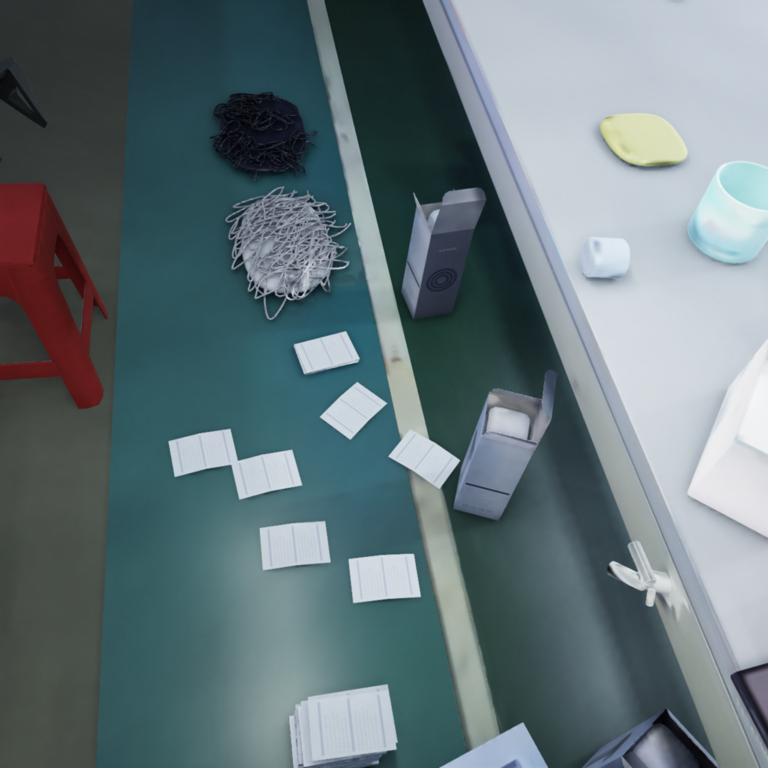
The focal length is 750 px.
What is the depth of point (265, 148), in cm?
136.7
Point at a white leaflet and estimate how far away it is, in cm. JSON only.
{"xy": [311, 536], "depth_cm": 95.7}
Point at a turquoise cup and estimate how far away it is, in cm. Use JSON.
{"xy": [734, 233], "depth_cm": 59.9}
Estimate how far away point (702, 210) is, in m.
0.615
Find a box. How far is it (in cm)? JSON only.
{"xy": [486, 471], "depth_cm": 91.7}
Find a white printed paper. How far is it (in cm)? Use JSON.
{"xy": [356, 713], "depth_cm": 76.7}
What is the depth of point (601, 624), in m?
0.934
